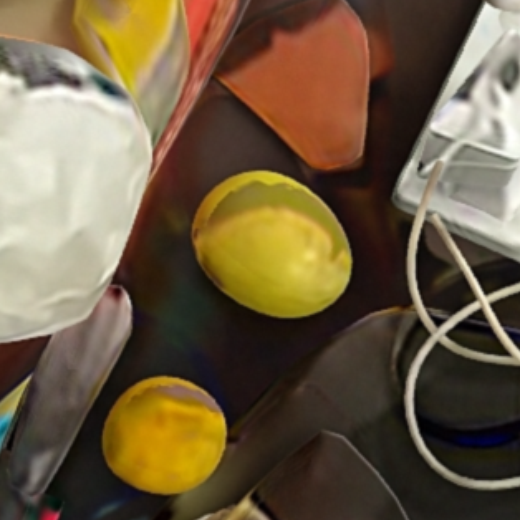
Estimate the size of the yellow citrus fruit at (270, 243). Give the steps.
Physical span ≈ 8.0 cm
Edge pixels: (215, 188), (330, 304)
Apparent span = √((330 − 215)² + (304 − 188)²) = 163 px
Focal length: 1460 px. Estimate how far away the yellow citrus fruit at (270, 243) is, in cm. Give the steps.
Distance from the camera = focal length × physical span / apparent span = 1460 × 8.0 / 163 = 71.7 cm
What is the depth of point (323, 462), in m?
0.680
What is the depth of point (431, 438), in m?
0.720
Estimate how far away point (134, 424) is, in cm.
67.4
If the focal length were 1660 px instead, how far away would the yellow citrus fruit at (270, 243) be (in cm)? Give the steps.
Distance from the camera = focal length × physical span / apparent span = 1660 × 8.0 / 163 = 81.5 cm
